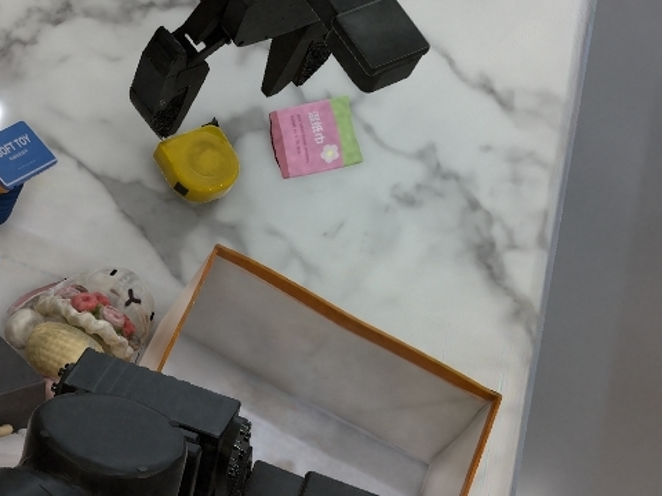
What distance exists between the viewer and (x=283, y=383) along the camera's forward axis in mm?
1618

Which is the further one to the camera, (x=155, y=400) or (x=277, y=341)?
(x=277, y=341)

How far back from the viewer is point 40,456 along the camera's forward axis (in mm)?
1108

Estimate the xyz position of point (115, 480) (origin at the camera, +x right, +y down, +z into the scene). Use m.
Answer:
(-0.099, 0.106, 1.100)

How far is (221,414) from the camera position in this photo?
121.9 centimetres

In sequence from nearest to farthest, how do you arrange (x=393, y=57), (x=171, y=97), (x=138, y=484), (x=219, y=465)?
(x=138, y=484), (x=219, y=465), (x=393, y=57), (x=171, y=97)

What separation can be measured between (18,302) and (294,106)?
28.5 cm

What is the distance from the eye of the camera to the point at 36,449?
1.111 metres

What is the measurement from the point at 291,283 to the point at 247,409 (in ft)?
0.390

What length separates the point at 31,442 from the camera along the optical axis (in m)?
1.117

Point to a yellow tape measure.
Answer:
(211, 159)

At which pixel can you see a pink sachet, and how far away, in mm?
(306, 145), 1728 mm

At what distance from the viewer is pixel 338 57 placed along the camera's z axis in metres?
1.460

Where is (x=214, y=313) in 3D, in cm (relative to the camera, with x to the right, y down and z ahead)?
(-7.7, 4.3, 158.4)

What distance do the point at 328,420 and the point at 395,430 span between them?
46 mm

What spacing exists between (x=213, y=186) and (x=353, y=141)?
0.442ft

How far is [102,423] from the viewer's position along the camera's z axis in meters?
1.132

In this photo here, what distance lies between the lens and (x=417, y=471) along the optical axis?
5.360 ft

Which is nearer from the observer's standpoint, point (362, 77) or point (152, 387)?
point (152, 387)
